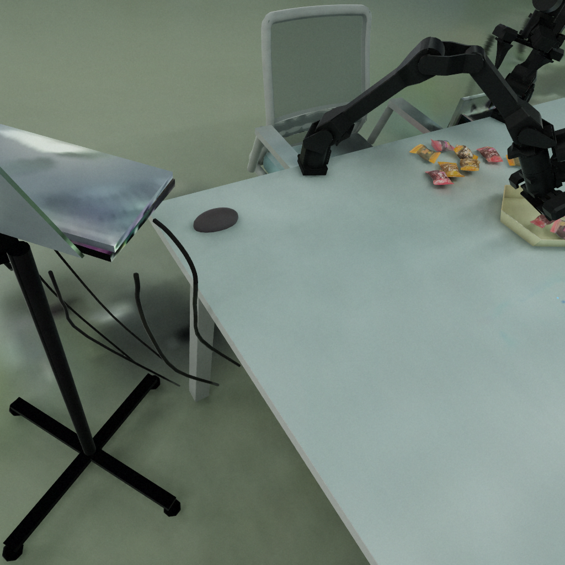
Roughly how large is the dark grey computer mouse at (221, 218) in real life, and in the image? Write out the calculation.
Actual size ≈ 10.0 cm
Edge pixels: (193, 224), (238, 215)
Apparent size = √((238 − 193)² + (224 − 215)²) = 46 px
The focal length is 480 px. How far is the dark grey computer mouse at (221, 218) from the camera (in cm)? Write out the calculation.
Depth = focal length × actual size / apparent size = 480 × 10.0 / 46 = 104.3 cm
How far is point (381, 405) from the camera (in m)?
0.801
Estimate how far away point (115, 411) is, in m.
1.423
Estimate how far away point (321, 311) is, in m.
0.913
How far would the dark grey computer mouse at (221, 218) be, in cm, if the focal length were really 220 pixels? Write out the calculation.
Depth = focal length × actual size / apparent size = 220 × 10.0 / 46 = 47.8 cm
